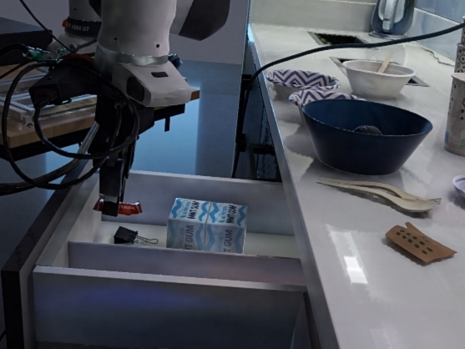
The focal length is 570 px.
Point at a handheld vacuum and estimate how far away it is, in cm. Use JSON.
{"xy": [393, 16], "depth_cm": 196.5}
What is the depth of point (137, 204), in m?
0.806
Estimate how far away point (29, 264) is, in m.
0.618
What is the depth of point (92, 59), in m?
0.737
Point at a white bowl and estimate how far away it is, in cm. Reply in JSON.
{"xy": [396, 76], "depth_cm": 112.6}
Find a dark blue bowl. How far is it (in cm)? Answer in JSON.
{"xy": [326, 127], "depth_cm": 73.4}
